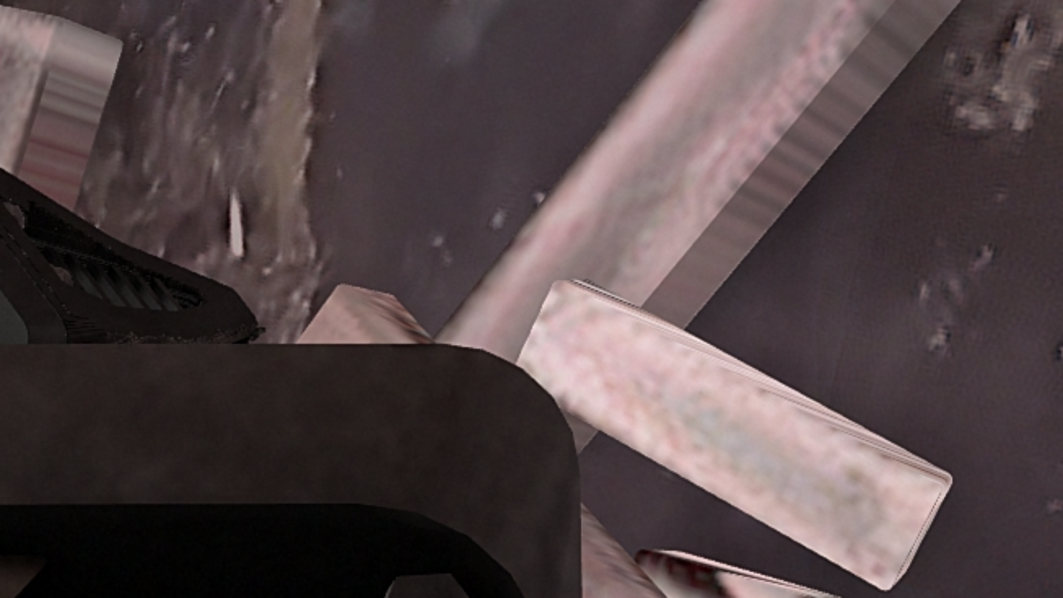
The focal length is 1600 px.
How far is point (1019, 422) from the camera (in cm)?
41.0
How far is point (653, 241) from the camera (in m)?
0.44
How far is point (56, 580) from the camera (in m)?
0.02
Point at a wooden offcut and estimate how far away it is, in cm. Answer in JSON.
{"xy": [678, 380], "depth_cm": 40.9}
